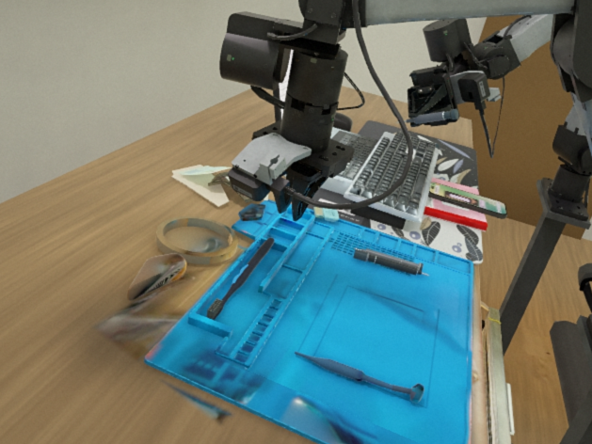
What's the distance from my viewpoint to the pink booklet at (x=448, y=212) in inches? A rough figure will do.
39 inches
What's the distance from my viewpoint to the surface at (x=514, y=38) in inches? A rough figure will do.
39 inches
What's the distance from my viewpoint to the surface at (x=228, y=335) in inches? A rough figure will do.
22 inches
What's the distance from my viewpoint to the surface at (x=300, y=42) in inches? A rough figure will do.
22 inches
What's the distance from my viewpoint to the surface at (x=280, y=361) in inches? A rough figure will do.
22 inches
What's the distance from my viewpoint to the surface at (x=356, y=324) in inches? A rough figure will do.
25 inches
